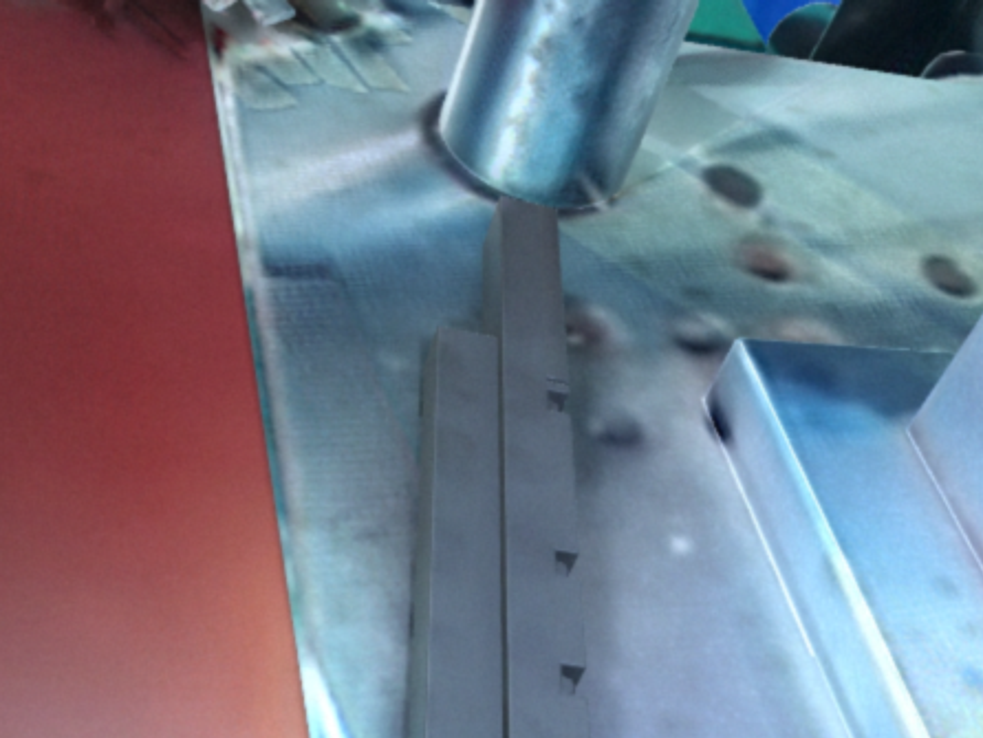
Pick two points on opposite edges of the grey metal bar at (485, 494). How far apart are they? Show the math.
Physical span ≈ 2.4 cm
Edges: (418, 494), (575, 494)
Span in the image = 575 - 418 = 157 px
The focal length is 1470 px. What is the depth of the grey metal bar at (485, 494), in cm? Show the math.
Depth = focal length · physical span / span in the image = 1470 · 2.4 / 157 = 22.5 cm
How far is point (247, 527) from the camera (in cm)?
21.6
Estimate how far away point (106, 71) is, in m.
0.283
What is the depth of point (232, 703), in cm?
19.5
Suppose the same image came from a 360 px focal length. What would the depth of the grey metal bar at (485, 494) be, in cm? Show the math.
Depth = focal length · physical span / span in the image = 360 · 2.4 / 157 = 5.5 cm
